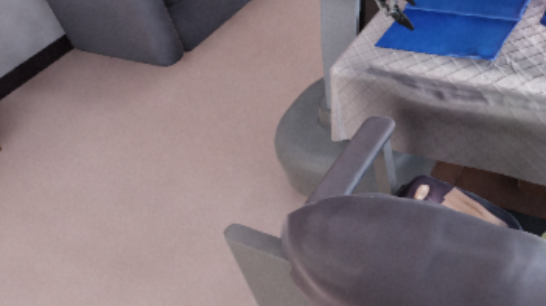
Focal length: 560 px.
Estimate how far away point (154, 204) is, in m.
2.133
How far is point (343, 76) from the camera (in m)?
1.304
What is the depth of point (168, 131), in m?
2.472
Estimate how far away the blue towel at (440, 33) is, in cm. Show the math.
Physical size ≈ 28.7 cm
Edge pixels: (388, 27), (505, 41)
Size in the image = √((505 - 388)² + (41 - 27)²) = 118 px
Depth = focal length · physical size / size in the image = 560 · 28.7 / 118 = 136.2 cm
